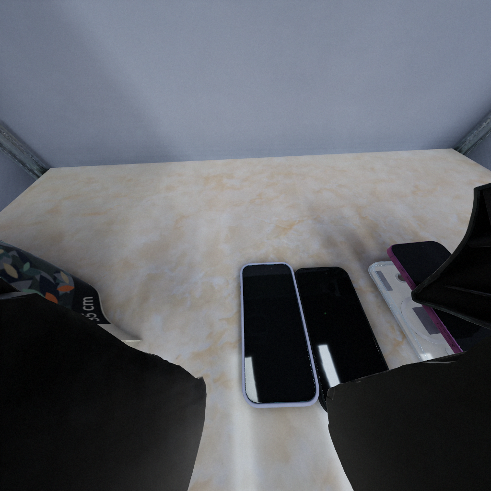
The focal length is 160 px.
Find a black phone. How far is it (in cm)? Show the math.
Pixel: (274, 301)
Edge pixels: (244, 334), (304, 332)
Size in the image = sqrt((304 - 244)^2 + (334 - 332)^2) = 60 px
Real size ≈ 6.9 cm
Depth = focal length * real size / size in the image = 160 * 6.9 / 60 = 18.4 cm
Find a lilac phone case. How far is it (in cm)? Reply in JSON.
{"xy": [294, 404], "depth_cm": 14.5}
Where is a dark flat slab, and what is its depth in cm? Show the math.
Pixel: (345, 320)
Edge pixels: (310, 337), (367, 324)
Size in the image = sqrt((367 - 310)^2 + (337 - 324)^2) = 58 px
Real size ≈ 7.0 cm
Depth = focal length * real size / size in the image = 160 * 7.0 / 58 = 19.3 cm
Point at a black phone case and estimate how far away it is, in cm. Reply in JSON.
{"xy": [321, 402], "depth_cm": 14.8}
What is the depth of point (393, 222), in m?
0.289
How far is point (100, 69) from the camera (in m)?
0.300
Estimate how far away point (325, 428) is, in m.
0.145
